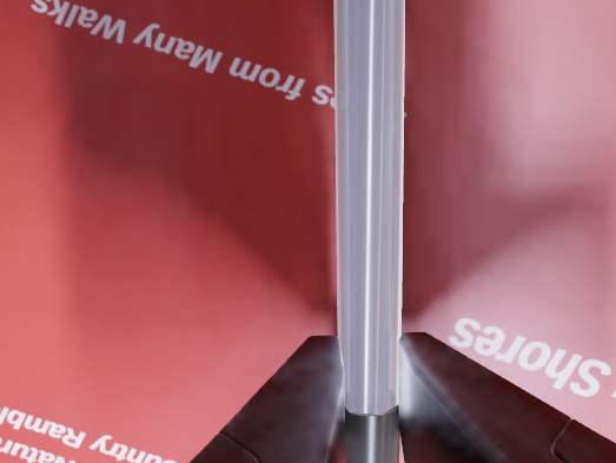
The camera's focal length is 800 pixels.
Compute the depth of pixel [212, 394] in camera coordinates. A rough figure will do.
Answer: about 5 inches
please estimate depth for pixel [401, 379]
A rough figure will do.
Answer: about 4 inches
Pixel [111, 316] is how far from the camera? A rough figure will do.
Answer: about 5 inches
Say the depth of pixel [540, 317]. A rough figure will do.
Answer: about 5 inches
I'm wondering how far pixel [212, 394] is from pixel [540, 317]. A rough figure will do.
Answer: about 2 inches
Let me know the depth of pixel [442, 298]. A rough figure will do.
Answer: about 5 inches
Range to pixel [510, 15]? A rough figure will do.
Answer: about 4 inches
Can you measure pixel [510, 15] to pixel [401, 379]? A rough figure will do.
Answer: about 2 inches
